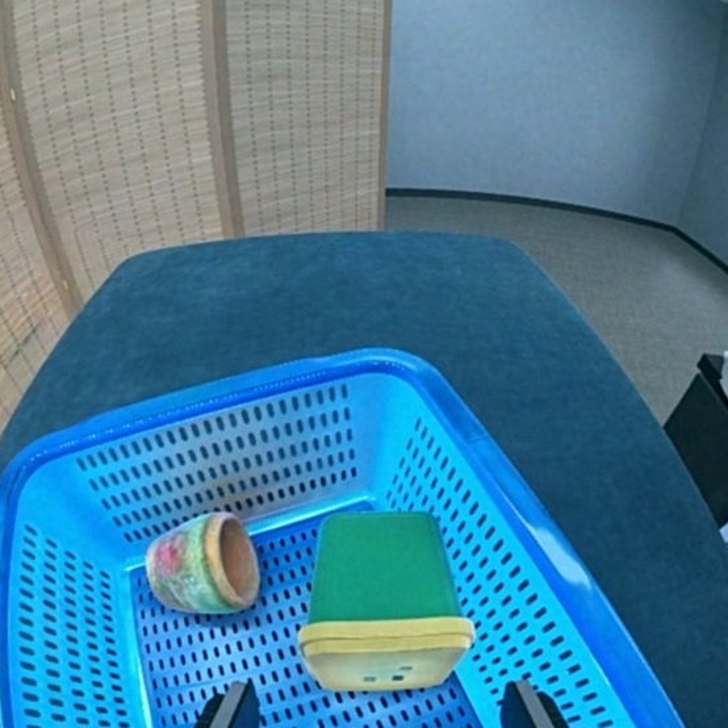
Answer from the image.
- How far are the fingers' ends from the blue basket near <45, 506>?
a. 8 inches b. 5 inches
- a
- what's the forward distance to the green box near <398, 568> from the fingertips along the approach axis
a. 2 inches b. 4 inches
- a
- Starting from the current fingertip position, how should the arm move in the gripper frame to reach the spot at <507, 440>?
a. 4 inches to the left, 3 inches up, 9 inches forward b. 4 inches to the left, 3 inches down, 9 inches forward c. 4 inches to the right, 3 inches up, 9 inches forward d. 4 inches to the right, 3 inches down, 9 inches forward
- c
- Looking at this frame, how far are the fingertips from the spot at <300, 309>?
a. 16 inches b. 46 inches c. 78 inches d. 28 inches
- a
